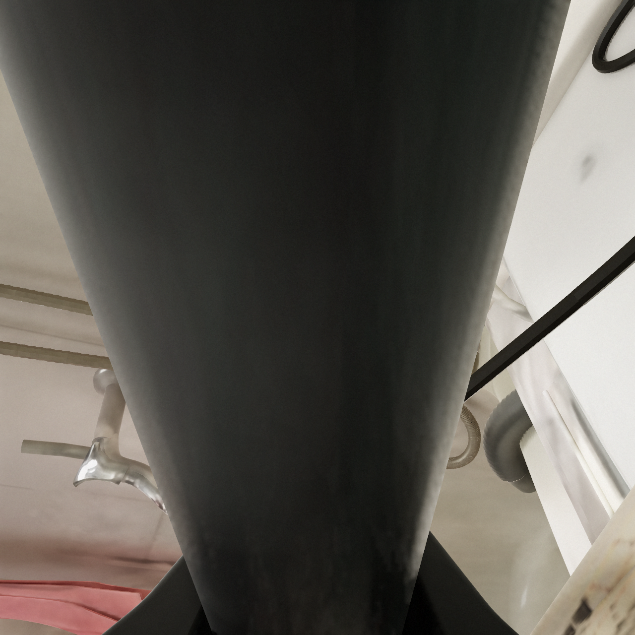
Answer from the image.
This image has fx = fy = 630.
1. how far left right up down to get on the black cord @ x=618, y=261
8.3 cm right and 1.8 cm up
2. How deep is the black cord @ x=618, y=261 relative to the fingertips, in the gripper's pointing direction?
8.5 cm
